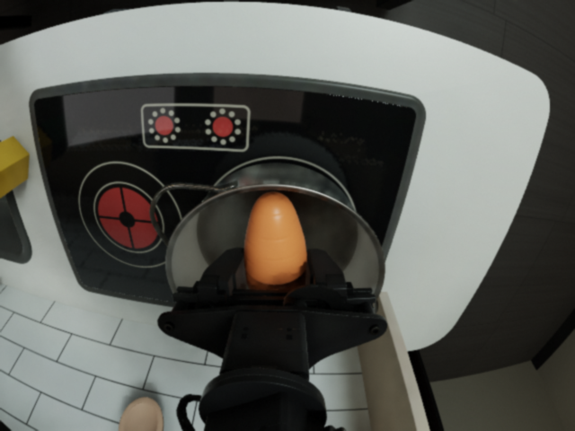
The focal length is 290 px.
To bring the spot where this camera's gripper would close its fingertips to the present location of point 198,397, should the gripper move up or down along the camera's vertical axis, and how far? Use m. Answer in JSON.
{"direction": "down", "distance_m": 0.041}

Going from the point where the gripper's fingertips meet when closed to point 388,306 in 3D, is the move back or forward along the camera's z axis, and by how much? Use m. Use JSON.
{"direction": "forward", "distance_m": 0.039}

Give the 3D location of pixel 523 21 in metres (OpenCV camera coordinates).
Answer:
(0.674, -0.553, 0.512)

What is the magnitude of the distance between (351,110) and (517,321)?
167.8 centimetres

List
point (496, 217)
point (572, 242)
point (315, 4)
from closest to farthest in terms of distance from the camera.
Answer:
point (496, 217) < point (315, 4) < point (572, 242)

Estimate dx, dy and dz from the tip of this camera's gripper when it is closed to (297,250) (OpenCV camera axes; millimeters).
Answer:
(12, -12, -27)

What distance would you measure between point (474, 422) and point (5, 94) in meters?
2.074

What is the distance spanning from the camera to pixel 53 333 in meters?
0.219

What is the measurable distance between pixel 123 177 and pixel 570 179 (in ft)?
4.379

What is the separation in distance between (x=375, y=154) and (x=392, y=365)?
0.145 m

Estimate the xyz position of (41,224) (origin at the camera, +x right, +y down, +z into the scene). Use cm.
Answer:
(-22.4, 0.9, 20.2)

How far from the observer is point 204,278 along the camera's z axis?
5.22 inches

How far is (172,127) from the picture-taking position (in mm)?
161

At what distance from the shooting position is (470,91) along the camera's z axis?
0.149 m

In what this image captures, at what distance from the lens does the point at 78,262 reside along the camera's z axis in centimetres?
21.7

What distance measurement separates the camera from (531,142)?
16.3cm

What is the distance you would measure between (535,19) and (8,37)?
162.9cm

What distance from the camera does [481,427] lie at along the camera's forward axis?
1098 millimetres

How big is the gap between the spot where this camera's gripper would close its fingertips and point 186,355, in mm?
143

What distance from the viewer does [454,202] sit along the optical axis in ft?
0.623

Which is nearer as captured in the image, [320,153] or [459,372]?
[320,153]

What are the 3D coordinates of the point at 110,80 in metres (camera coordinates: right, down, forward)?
(-0.109, -0.083, 0.144)

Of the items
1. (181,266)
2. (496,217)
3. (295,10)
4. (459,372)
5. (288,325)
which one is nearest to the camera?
(288,325)

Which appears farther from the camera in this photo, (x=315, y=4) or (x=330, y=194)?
(x=315, y=4)

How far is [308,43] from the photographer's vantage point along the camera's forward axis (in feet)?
0.463

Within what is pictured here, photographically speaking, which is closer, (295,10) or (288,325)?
(288,325)

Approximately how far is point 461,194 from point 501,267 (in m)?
1.091
